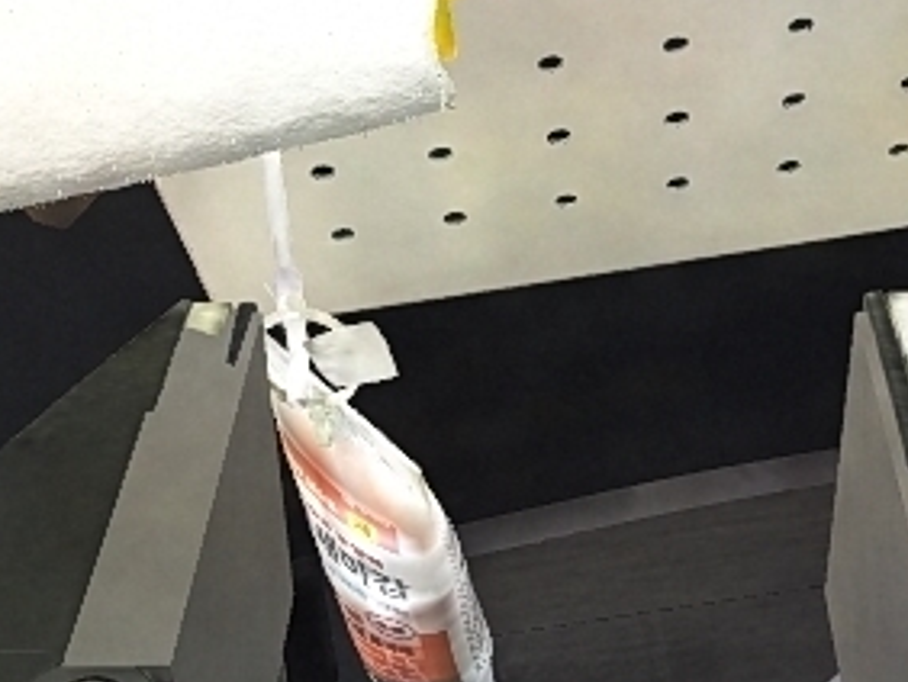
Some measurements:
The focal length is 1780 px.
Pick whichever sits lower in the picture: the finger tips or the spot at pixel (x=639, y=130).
the finger tips

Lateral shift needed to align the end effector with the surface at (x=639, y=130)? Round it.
2 centimeters right

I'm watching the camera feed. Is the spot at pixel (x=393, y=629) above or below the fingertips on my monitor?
below

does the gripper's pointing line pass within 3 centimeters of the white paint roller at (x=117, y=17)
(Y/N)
N

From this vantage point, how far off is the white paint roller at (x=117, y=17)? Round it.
about 23 centimeters

